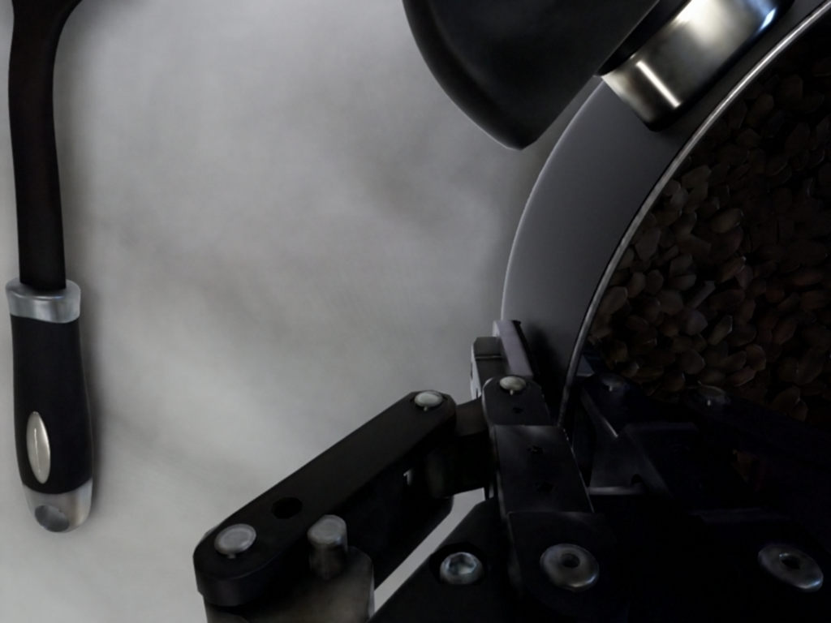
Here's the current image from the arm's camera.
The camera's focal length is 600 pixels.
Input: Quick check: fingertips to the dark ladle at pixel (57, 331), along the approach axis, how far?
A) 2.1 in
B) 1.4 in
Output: A)
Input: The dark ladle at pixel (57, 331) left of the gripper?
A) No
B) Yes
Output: B)
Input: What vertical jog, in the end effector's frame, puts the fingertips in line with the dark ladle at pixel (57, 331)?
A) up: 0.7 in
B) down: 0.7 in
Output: B)
